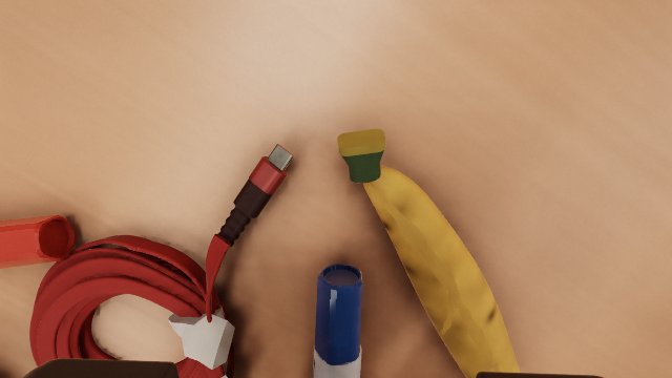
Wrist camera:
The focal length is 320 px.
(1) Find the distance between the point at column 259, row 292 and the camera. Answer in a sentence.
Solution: Measured from the camera, the point at column 259, row 292 is 12.8 cm away.
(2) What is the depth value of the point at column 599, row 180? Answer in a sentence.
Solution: The point at column 599, row 180 lies at roughly 11.0 cm from the camera.
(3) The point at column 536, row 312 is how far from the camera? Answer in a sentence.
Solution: Seen from the camera, the point at column 536, row 312 lies at a depth of 12.6 cm.
